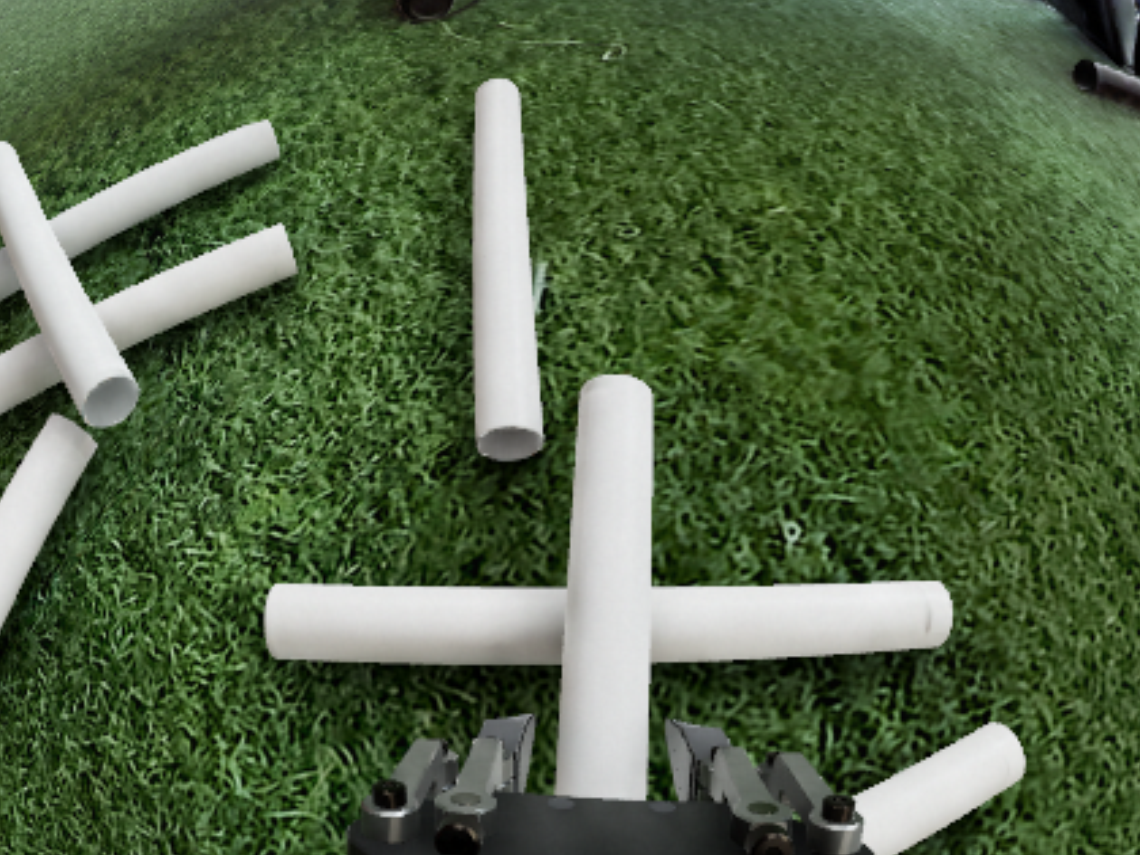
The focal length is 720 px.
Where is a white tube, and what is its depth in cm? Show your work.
Pixel: (603, 525)
Edge pixels: (567, 584), (651, 589)
Size in the image = √((651 - 567)² + (589 - 584)²) = 84 px
Actual size ≈ 2.9 cm
Distance from the camera = focal length × actual size / size in the image = 720 × 2.9 / 84 = 24.9 cm
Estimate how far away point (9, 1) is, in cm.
58.9
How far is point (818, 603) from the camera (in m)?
0.276
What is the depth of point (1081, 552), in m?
0.339
